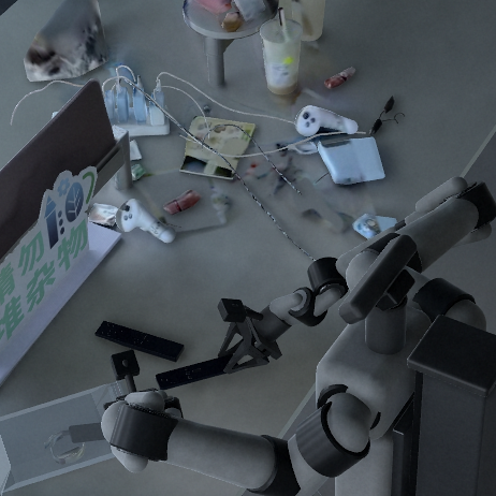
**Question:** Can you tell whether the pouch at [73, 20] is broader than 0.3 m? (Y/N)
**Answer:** N

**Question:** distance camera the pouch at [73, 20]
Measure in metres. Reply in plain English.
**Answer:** The camera is 3.87 m from the pouch at [73, 20].

